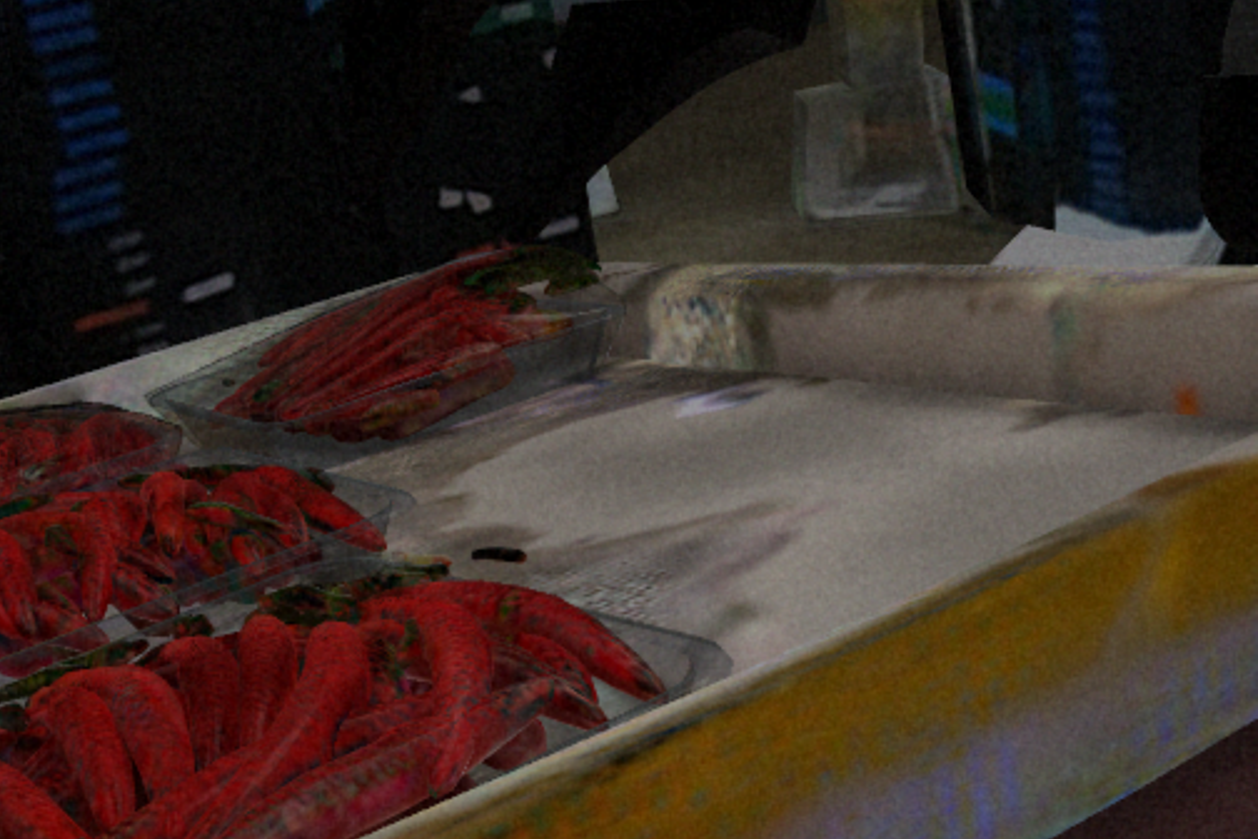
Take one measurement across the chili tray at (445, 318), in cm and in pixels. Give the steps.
True span ≈ 13.4 cm
Edges: (187, 438), (608, 289)
Apparent span = √((608 − 187)² + (438 − 289)²) = 447 px
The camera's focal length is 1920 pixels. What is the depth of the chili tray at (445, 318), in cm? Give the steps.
Depth = focal length × true span / apparent span = 1920 × 13.4 / 447 = 57.6 cm
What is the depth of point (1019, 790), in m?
0.256
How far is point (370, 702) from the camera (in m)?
0.291
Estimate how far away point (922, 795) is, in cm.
24.7
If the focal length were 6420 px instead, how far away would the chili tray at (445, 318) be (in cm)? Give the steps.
Depth = focal length × true span / apparent span = 6420 × 13.4 / 447 = 192.5 cm
